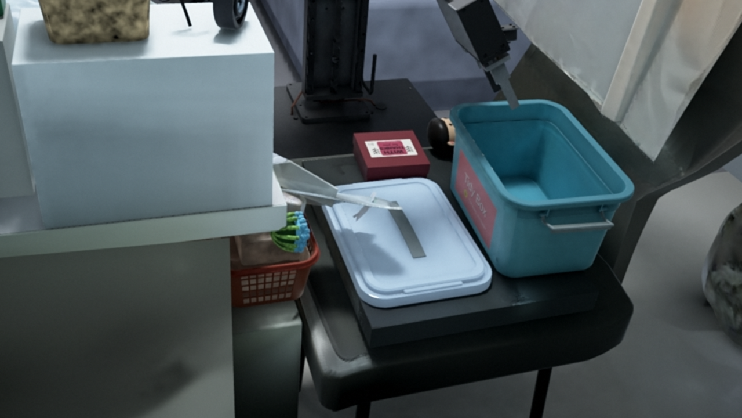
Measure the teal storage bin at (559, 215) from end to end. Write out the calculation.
Actual size ≈ 28.4 cm
Edges: (452, 192), (632, 183)
Size in the image = sqrt((632 - 452)^2 + (192 - 183)^2) = 180 px
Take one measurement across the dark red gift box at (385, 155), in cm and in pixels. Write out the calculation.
Actual size ≈ 12.0 cm
Edges: (355, 157), (425, 154)
Size in the image = sqrt((425 - 355)^2 + (157 - 154)^2) = 70 px
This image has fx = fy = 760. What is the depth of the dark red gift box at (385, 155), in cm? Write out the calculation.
Distance = focal length * actual size / size in the image = 760 * 12.0 / 70 = 130.3 cm
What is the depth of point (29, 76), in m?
0.68
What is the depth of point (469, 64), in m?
2.56
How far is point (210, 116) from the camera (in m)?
0.76
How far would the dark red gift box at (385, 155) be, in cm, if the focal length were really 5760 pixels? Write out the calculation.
Distance = focal length * actual size / size in the image = 5760 * 12.0 / 70 = 987.4 cm
